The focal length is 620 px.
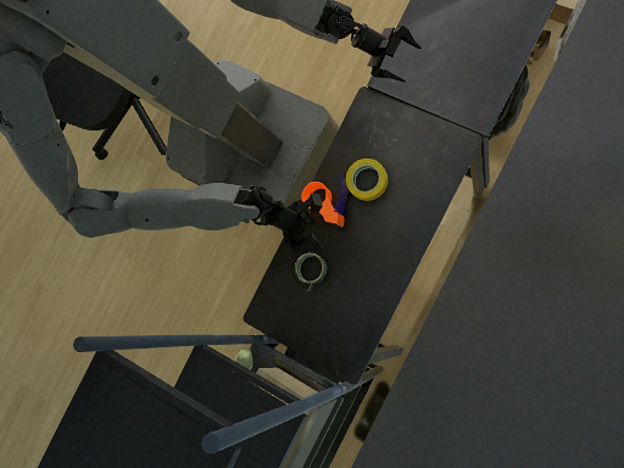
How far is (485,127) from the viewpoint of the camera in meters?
1.75

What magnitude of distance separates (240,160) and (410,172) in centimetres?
90.7

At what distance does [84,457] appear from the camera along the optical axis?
106.5cm

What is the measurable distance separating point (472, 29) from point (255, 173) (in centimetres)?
101.9

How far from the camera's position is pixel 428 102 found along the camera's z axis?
5.913ft

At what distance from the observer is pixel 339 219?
1.78 metres

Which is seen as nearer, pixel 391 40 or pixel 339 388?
pixel 391 40

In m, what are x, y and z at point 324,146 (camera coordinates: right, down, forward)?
(0.052, -0.351, 2.506)

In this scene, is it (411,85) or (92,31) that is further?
(411,85)

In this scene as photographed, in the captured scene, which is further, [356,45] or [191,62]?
[191,62]

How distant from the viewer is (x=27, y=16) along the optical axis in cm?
121.2

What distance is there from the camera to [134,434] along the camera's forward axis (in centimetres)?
104.5

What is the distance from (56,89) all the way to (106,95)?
24.1 cm

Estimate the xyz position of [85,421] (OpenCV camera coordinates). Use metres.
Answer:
(-0.391, 0.323, 1.075)

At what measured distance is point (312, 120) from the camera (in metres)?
2.43

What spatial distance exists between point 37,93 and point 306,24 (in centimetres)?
64.4

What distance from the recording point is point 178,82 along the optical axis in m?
1.67
